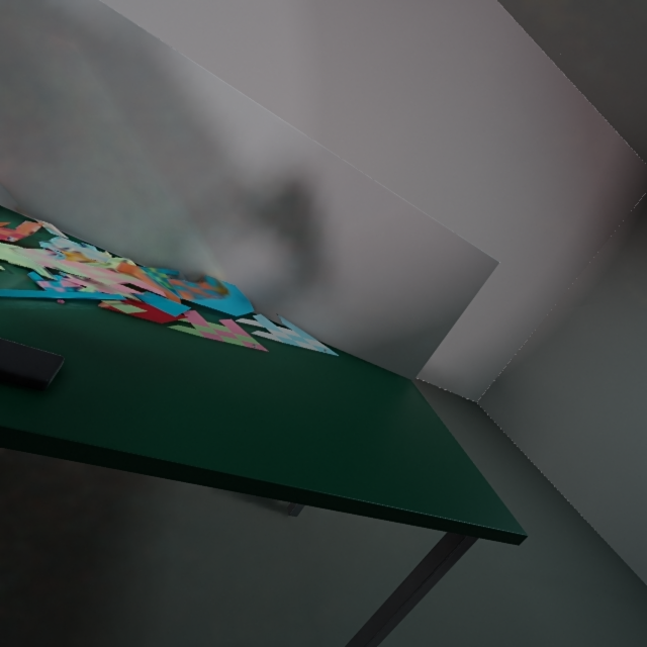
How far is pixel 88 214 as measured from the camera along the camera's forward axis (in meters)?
0.849

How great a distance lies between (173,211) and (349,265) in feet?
1.502

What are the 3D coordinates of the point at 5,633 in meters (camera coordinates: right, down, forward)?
(-0.682, 0.664, 0.808)

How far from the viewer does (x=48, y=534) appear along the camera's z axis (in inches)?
39.56

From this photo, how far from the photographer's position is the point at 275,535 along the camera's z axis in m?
1.371

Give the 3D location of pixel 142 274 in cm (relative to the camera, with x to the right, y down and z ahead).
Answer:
(-40.6, -11.0, 84.2)

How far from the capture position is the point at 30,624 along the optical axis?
0.840 metres

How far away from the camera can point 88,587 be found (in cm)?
95.1

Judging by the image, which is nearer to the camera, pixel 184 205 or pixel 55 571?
pixel 184 205

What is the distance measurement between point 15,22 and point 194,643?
1.418 m

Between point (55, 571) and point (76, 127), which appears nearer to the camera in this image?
point (76, 127)

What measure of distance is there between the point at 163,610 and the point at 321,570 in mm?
560

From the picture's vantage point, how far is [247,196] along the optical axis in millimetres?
899

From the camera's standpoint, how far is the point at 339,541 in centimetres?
150.1

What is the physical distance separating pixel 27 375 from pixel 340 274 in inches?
28.85

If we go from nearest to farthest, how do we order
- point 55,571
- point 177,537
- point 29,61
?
point 29,61 → point 55,571 → point 177,537

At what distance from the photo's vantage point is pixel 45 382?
1.511ft

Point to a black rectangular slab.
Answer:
(42, 364)
